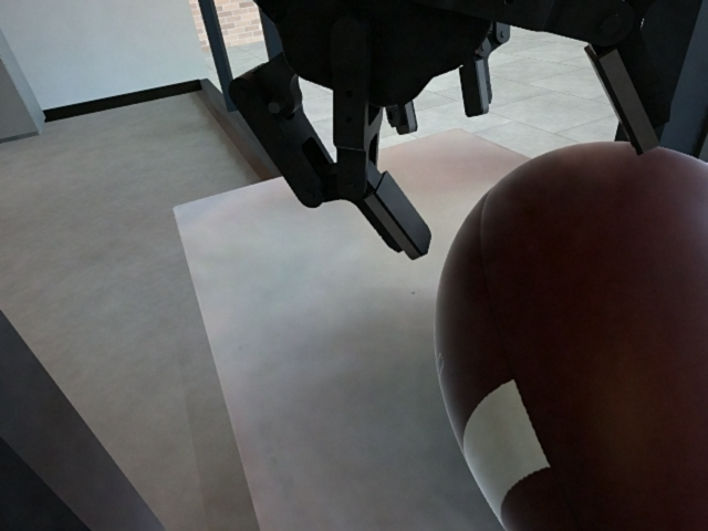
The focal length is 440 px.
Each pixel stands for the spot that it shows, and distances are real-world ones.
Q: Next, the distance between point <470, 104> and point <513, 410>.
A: 10.4 inches.
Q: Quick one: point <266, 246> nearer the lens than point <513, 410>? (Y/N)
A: N.
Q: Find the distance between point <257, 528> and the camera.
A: 36.5 inches.
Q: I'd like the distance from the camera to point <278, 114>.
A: 6.9 inches.
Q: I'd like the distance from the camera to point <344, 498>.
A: 8.9 inches.
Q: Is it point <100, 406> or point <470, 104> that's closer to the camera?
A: Point <470, 104>.
